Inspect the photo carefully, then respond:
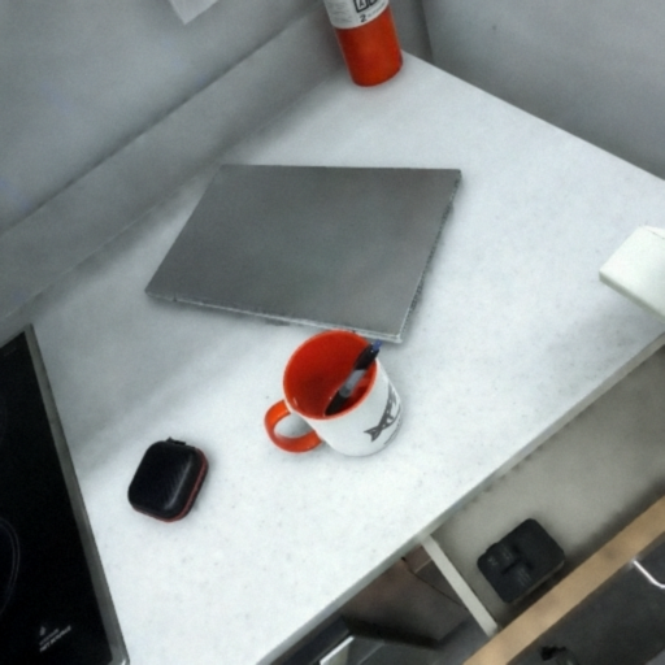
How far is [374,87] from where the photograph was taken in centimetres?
78.4

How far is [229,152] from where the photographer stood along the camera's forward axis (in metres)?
0.82

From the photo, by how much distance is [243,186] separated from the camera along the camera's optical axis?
734 millimetres

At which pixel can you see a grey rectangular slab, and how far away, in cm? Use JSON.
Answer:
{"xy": [351, 217], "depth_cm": 63.2}

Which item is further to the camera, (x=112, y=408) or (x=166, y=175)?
(x=166, y=175)

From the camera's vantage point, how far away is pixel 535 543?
520mm

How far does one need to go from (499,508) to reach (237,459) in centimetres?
29.2

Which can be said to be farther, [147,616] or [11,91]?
[11,91]

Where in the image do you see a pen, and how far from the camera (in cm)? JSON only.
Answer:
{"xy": [372, 355], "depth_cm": 41.7}

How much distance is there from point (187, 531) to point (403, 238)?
14.84 inches

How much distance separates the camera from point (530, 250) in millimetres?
551

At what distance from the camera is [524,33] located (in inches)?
26.55

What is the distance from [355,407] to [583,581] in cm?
22.8

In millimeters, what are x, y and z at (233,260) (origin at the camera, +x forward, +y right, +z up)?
(662, -124, 90)

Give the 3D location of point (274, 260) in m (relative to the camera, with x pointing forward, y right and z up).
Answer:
(0.637, -0.069, 0.086)

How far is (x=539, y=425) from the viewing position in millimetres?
457

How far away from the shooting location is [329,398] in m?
0.53

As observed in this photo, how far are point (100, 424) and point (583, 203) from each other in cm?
59.4

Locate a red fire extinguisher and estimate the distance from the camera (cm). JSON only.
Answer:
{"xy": [376, 44], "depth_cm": 73.5}

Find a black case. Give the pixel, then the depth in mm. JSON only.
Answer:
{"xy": [157, 487], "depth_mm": 516}

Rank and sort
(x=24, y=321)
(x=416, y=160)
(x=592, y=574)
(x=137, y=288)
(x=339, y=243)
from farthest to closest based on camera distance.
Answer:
(x=24, y=321) > (x=137, y=288) > (x=416, y=160) > (x=339, y=243) > (x=592, y=574)
